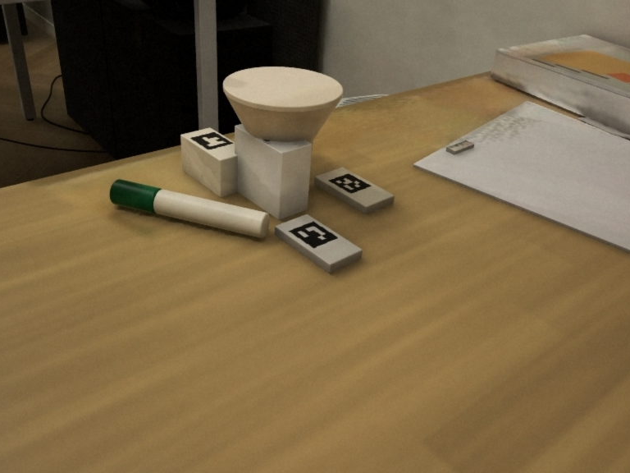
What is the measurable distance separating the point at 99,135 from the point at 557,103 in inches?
65.41

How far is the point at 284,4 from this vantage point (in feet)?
4.988

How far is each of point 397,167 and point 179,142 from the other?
109.6cm

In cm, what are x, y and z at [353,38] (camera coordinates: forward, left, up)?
(138.0, -8.3, 43.4)

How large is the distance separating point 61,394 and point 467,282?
26.7 centimetres

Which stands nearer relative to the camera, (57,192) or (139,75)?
(57,192)

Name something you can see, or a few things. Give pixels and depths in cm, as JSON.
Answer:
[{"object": "white stand", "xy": [284, 117], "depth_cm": 45.3}]

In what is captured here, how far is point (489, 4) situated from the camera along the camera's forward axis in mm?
1080

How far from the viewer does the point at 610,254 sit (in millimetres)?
483

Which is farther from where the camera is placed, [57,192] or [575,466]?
[57,192]

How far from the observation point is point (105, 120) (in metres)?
1.989

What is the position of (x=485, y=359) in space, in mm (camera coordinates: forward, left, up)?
(374, -101, -73)

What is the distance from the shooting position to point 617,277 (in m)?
0.457

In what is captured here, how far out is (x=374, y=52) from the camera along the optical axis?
1.339 m

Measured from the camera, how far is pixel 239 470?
29.7 cm

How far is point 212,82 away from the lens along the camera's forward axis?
131.6cm

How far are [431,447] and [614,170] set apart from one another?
1.351 feet

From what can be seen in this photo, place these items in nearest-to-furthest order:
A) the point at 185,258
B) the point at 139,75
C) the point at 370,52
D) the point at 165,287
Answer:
the point at 165,287 < the point at 185,258 < the point at 370,52 < the point at 139,75
